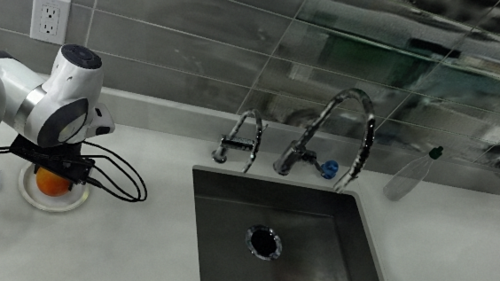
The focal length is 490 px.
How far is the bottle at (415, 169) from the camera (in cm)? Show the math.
True span ~ 21.8 cm
Endpoints: (387, 198), (439, 146)
Span in the image = sqrt((439 - 387)**2 + (198 - 146)**2) = 74 px
Distance from the camera = focal length * true span / span in the image = 490 * 21.8 / 74 = 144.4 cm
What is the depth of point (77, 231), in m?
1.05
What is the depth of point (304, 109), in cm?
129.2
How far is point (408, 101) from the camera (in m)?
1.30
